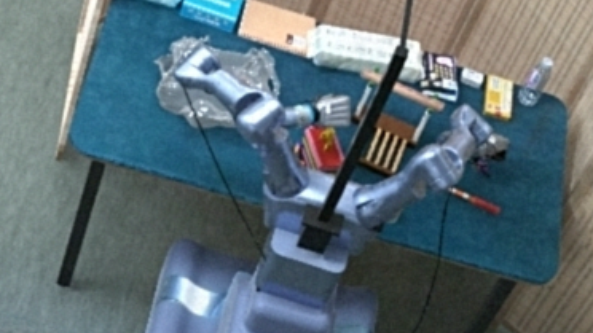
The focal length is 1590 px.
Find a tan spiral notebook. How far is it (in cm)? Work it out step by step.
Location: (273, 27)
Edge pixels: (242, 17), (307, 37)
Size in pixels = √((307 - 242)² + (37 - 17)²) = 68 px
True size ≈ 19.9 cm
Depth = focal length · true size / size in pixels = 1590 · 19.9 / 68 = 465.3 cm
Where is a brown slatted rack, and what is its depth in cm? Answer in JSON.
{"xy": [396, 126], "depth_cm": 455.8}
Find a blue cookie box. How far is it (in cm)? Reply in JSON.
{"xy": [220, 0], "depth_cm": 463.5}
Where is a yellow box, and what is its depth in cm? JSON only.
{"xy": [496, 85], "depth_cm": 481.0}
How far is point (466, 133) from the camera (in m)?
3.994
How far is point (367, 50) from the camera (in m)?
4.661
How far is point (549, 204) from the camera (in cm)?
458.0
